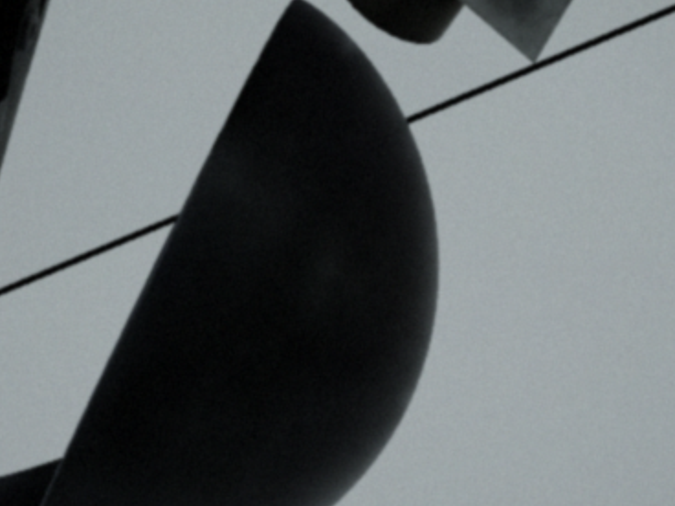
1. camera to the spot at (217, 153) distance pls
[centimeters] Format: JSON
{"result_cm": 49}
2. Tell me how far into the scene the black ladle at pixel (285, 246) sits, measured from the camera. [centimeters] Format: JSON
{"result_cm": 49}
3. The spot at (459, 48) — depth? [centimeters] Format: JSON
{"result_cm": 124}
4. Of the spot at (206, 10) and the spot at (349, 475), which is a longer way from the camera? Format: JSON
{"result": "spot at (206, 10)"}
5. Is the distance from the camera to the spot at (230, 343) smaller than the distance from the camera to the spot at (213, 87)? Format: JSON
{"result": true}
